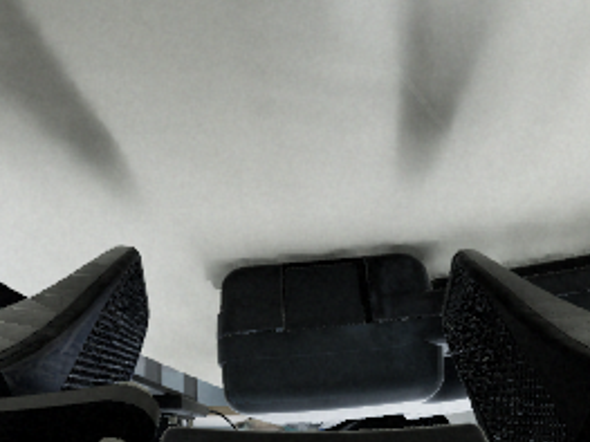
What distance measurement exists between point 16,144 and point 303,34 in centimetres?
8.2

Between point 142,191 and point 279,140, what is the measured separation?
4.7 cm

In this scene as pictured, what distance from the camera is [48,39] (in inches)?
3.42

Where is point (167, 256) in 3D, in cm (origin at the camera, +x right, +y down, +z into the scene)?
(-4.9, 1.4, 18.8)

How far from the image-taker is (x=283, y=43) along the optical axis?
93 millimetres

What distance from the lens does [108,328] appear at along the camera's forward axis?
9.7 cm

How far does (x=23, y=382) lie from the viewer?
0.197ft

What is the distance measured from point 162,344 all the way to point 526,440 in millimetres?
289

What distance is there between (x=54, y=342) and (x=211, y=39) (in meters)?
0.06

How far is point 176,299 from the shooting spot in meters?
0.24

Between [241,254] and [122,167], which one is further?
[241,254]

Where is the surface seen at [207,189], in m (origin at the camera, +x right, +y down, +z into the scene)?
(-0.025, -0.009, 0.144)

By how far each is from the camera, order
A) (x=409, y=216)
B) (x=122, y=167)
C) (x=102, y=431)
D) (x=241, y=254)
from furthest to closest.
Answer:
(x=241, y=254) > (x=409, y=216) > (x=122, y=167) > (x=102, y=431)

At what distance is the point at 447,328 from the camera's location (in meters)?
0.12

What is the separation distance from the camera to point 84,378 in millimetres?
83

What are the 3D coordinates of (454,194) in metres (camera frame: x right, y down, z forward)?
(0.051, -0.008, 0.154)

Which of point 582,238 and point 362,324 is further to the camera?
point 582,238

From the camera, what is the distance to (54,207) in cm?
15.0

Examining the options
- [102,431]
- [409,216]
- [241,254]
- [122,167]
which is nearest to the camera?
[102,431]

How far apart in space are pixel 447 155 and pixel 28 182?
0.12 metres

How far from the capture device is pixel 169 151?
125 mm

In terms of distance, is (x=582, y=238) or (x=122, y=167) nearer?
(x=122, y=167)
